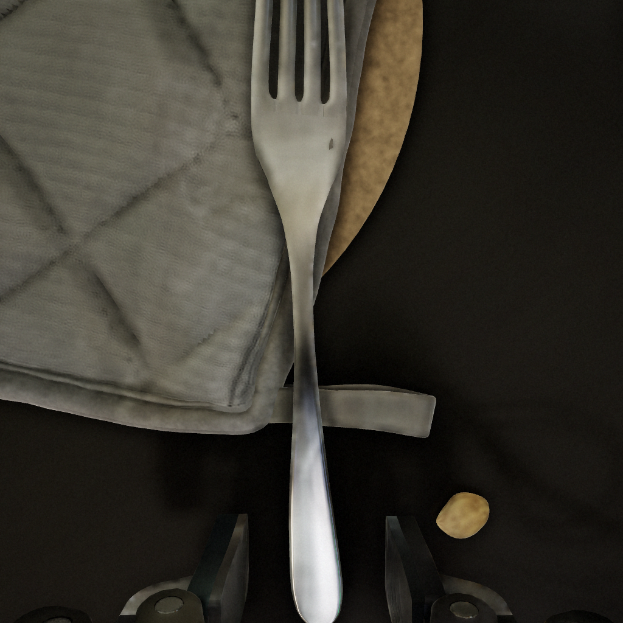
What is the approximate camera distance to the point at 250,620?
0.172 metres

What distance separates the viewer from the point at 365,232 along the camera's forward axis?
0.548ft

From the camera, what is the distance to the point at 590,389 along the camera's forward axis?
0.170 metres

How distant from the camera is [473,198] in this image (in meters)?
0.167

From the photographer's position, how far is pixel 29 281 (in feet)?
0.494

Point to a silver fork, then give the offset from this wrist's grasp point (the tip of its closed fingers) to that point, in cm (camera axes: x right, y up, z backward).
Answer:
[277,125], offset (-0.9, 10.6, 1.1)

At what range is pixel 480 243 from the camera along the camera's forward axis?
16.7cm

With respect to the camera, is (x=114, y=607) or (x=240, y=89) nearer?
(x=240, y=89)

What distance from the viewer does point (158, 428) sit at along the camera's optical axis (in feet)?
0.507

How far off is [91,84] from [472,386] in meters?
0.123

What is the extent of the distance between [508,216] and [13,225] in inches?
4.97

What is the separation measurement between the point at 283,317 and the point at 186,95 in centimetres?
5.8

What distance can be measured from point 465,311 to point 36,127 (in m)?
0.118

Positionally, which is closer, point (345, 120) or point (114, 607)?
point (345, 120)

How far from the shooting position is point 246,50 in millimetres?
146

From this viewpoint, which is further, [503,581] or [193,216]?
[503,581]

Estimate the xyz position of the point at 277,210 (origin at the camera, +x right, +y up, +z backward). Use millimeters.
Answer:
(-8, 24, -149)

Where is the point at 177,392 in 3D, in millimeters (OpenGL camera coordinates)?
(-33, -20, -154)
